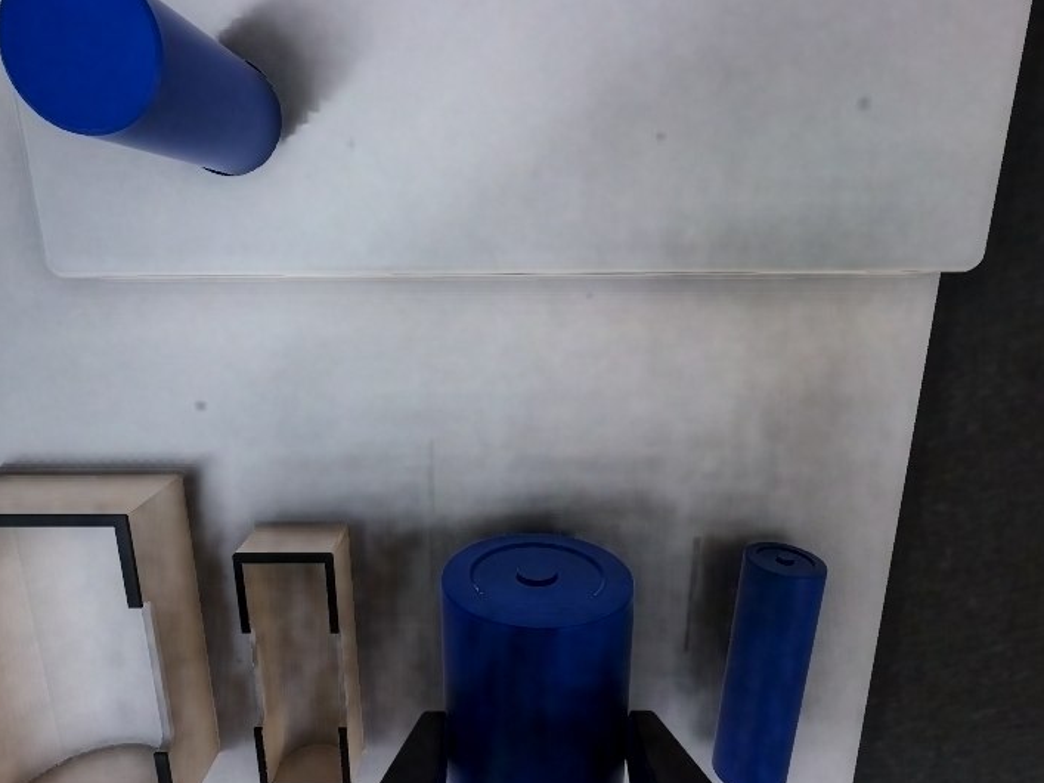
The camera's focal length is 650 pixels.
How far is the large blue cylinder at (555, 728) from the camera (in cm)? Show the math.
Real span ≈ 3.0 cm
Edge pixels: (447, 728), (627, 728)
Span in pixels = 627 - 447 = 180 px
Distance = focal length × real span / span in pixels = 650 × 3.0 / 180 = 10.8 cm
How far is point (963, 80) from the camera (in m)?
0.096
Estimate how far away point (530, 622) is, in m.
0.097
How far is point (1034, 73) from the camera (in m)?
0.114
